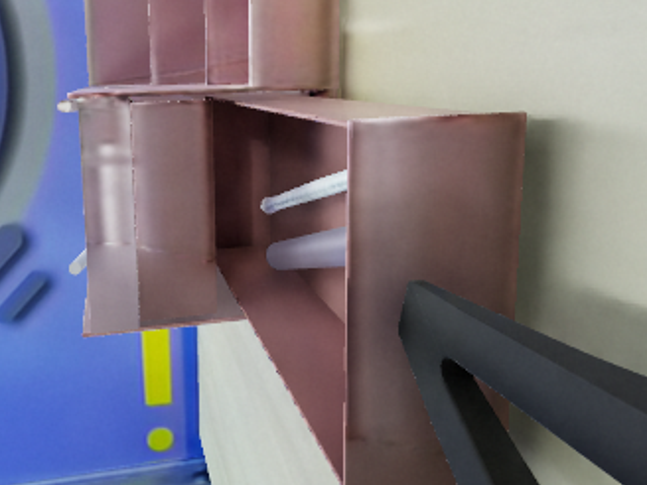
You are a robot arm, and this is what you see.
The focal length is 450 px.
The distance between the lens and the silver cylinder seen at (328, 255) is 176 mm.
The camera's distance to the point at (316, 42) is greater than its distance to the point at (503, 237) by 60 mm.
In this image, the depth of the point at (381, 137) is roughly 99 mm.
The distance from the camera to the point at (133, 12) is 273 mm.
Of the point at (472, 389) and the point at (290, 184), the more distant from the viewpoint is the point at (290, 184).
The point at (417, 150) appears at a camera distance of 103 mm.
